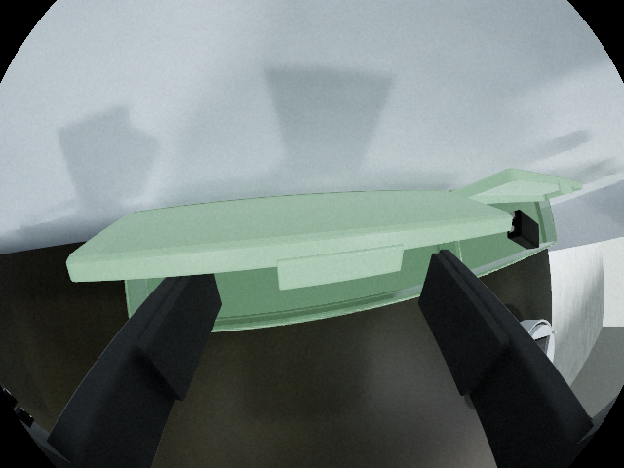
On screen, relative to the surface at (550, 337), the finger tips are higher.
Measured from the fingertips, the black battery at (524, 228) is 20.2 cm away.
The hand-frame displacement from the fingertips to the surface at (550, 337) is 21.8 cm to the right, 9.4 cm down and 1.1 cm forward.
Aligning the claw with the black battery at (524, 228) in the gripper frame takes 18.6 cm to the right and 1.4 cm down.
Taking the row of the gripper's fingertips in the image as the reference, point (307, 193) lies above it.
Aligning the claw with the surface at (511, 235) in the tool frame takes 17.5 cm to the right and 2.3 cm down.
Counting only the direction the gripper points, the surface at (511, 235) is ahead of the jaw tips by 8.4 cm.
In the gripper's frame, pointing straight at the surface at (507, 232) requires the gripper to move down.
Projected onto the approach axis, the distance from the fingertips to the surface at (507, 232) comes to 9.0 cm.
